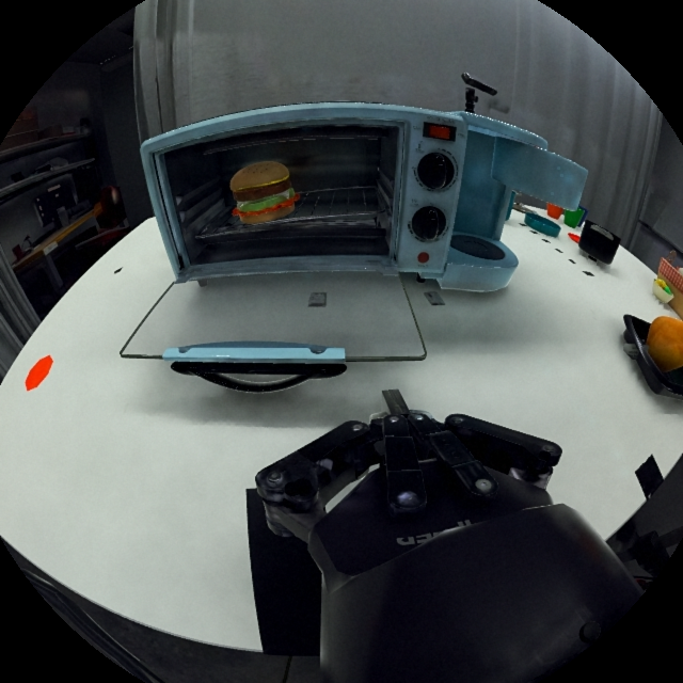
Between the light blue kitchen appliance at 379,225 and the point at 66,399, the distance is 18.2 inches.
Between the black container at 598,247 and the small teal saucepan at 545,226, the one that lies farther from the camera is the small teal saucepan.
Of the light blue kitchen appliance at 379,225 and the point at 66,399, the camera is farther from the light blue kitchen appliance at 379,225.
